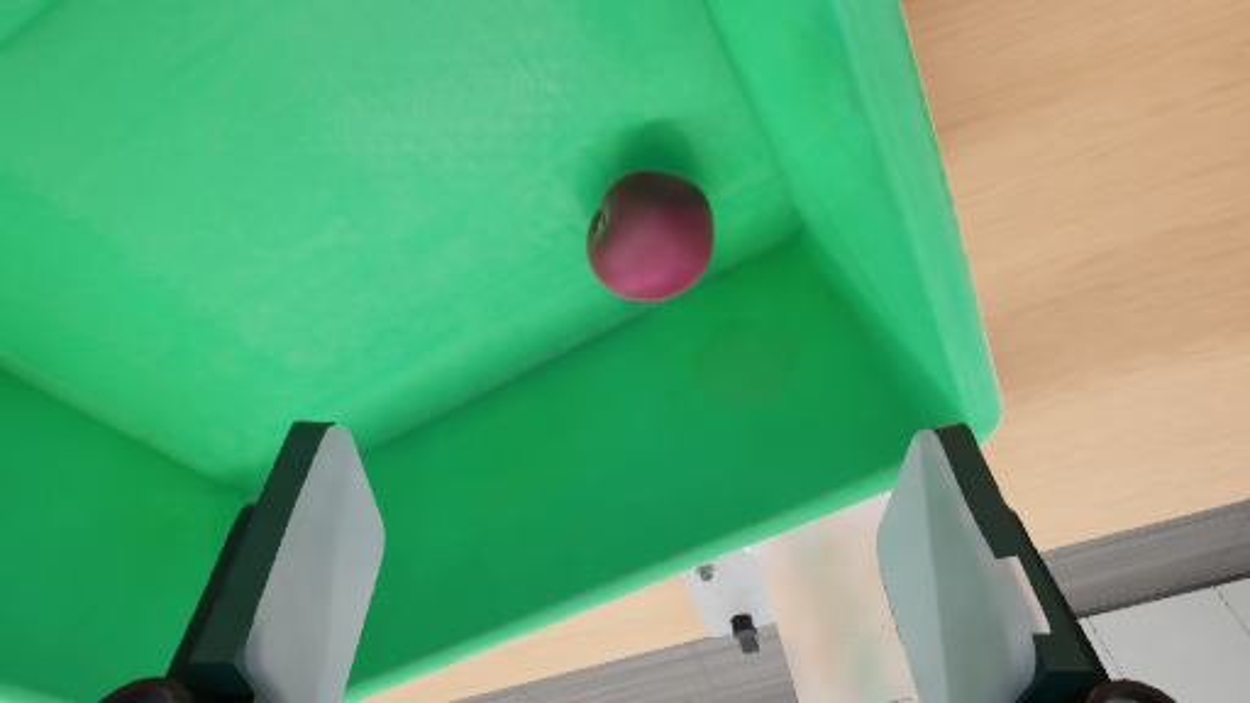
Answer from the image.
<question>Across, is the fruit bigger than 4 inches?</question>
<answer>no</answer>
